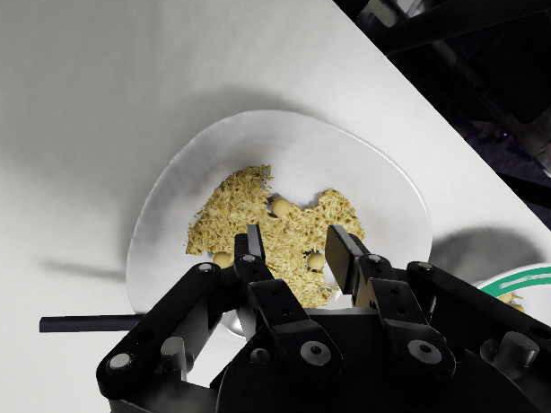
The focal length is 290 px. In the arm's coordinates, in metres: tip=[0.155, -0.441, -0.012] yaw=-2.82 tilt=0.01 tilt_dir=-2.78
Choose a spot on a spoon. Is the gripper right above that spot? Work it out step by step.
Spoon: at (54, 325)
Where the gripper would land: (278, 206)
Error right in the image: about -0.157 m
Error up in the image: about -0.071 m
Image right, in the arm's axes = (cos(yaw), sin(yaw)) = (cos(-2.82), sin(-2.82)) = (-0.949, -0.316)
Image up, in the arm's axes = (-sin(yaw), cos(yaw)) = (0.316, -0.949)
Move = error right * image right + error up * image up = -0.157 * (-0.949, -0.316) + (-0.071) * (0.316, -0.949) = (0.127, 0.117) m
New position = tip + move = (0.155, -0.441) + (0.127, 0.117) = (0.282, -0.324) m
Distance to move = sqrt(0.127^2 + 0.117^2) = 0.173 m
Lined up (within 0.02 m)? 0.173 >= 0.02, so no
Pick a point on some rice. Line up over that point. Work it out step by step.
Rice: at (304, 291)
Where the gripper would land: (278, 206)
Error right in the image: about 0.029 m
Error up in the image: about -0.081 m
Image right, in the arm's axes = (cos(yaw), sin(yaw)) = (cos(-2.82), sin(-2.82)) = (-0.949, -0.316)
Image up, in the arm's axes = (-sin(yaw), cos(yaw)) = (0.316, -0.949)
Move = error right * image right + error up * image up = 0.029 * (-0.949, -0.316) + (-0.081) * (0.316, -0.949) = (-0.053, 0.068) m
New position = tip + move = (0.155, -0.441) + (-0.053, 0.068) = (0.102, -0.373) m
Distance to move = sqrt((-0.053)^2 + 0.068^2) = 0.086 m
Lined up before moving (within 0.02 m)? 0.086 >= 0.02, so no
